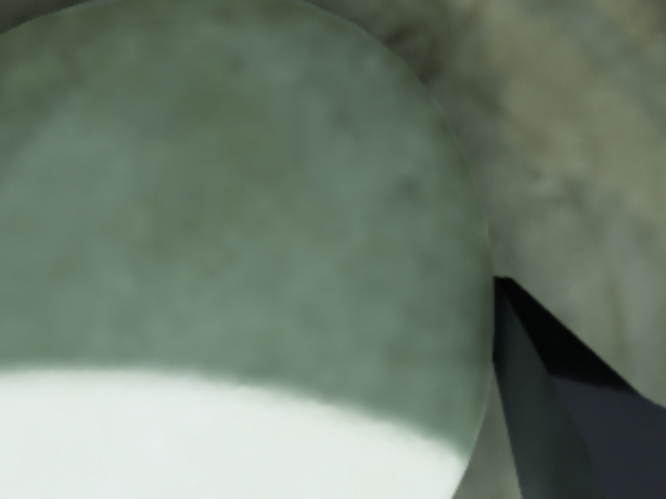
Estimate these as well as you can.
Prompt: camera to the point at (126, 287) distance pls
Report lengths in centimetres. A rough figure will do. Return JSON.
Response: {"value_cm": 13}

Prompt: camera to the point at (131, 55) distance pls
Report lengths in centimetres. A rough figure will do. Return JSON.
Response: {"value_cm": 13}

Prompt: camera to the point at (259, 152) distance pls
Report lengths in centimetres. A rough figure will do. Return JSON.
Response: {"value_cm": 13}

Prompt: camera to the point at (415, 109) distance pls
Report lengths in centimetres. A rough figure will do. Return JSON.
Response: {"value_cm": 13}

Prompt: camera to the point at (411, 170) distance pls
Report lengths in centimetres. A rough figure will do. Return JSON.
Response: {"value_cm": 13}

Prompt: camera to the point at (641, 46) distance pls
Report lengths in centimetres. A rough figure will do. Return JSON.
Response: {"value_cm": 16}

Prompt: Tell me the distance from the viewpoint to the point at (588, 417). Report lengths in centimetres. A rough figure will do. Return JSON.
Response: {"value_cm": 11}

